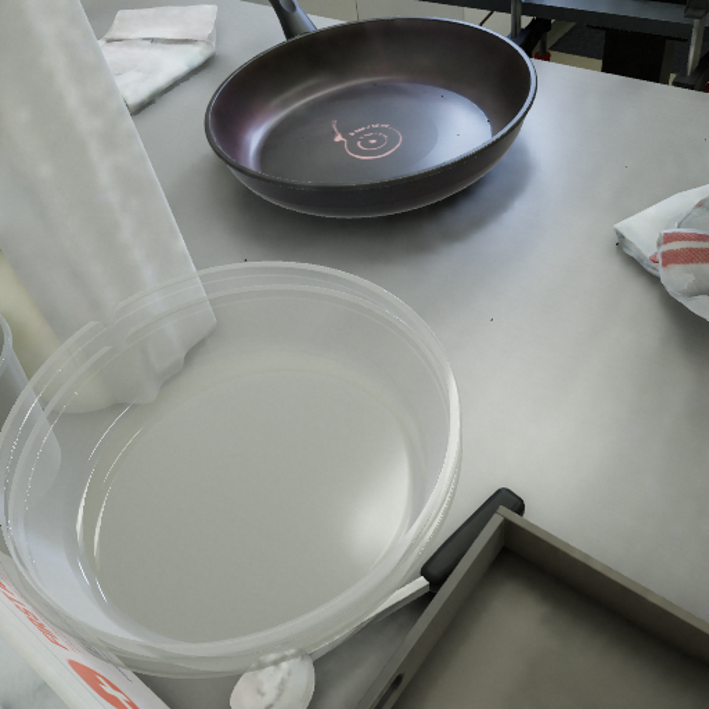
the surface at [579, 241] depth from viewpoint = 22.6 inches
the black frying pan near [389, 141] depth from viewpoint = 27.8 inches
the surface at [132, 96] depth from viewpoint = 32.2 inches
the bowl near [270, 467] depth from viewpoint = 17.5 inches
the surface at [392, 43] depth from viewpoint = 30.9 inches
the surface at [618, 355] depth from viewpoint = 19.3 inches
